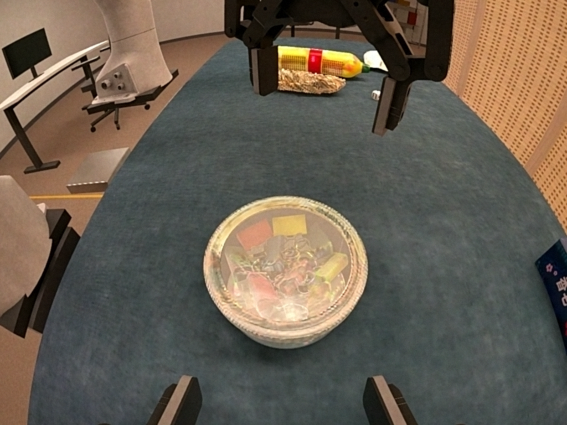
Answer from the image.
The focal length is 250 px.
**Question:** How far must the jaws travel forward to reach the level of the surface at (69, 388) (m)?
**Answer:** 0.008 meters.

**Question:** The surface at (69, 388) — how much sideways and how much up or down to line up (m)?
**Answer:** 0.187 meters to the left, then 0.066 meters down.

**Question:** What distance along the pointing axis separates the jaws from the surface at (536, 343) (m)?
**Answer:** 0.024 meters.

